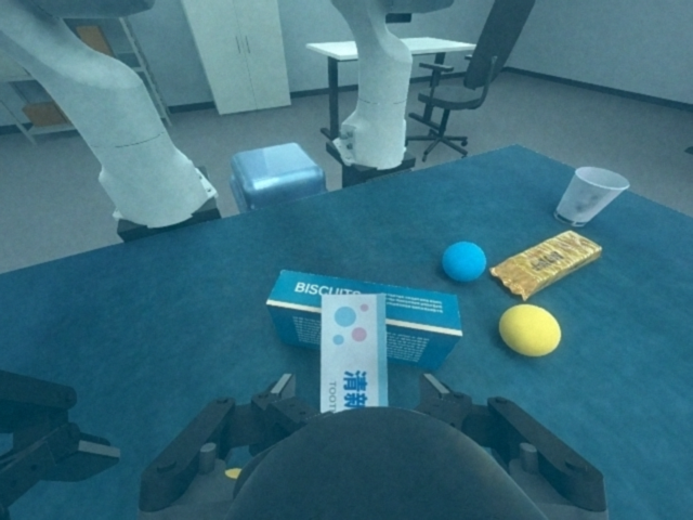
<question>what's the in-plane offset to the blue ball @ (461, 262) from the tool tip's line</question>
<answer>Shift 162 millimeters right and 110 millimeters up.</answer>
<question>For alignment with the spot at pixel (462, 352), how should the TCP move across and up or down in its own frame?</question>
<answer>Aligning the claw with the spot at pixel (462, 352) in the end effector's frame takes 143 millimeters right and 10 millimeters down.</answer>
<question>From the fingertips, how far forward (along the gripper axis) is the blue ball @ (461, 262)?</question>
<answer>Around 179 millimeters to go.</answer>
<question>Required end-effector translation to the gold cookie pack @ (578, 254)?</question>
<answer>Shift 362 millimeters right, 128 millimeters up and 207 millimeters forward.</answer>
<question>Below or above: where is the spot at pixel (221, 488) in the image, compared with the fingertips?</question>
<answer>In the image, the spot at pixel (221, 488) is below the fingertips.</answer>
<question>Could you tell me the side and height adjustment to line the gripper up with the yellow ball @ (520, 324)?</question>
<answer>The move is 198 millimeters right and 29 millimeters up.</answer>
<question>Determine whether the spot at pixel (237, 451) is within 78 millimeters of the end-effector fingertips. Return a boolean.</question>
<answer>false</answer>
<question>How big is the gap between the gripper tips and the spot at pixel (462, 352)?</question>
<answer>Around 208 millimeters to the spot at pixel (462, 352).</answer>
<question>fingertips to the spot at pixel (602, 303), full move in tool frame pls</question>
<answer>The move is 378 millimeters right, 50 millimeters up and 196 millimeters forward.</answer>
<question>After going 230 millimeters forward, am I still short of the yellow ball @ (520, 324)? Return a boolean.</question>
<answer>false</answer>
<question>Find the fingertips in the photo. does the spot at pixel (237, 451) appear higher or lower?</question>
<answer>In the photo, the spot at pixel (237, 451) appears lower than the fingertips.</answer>
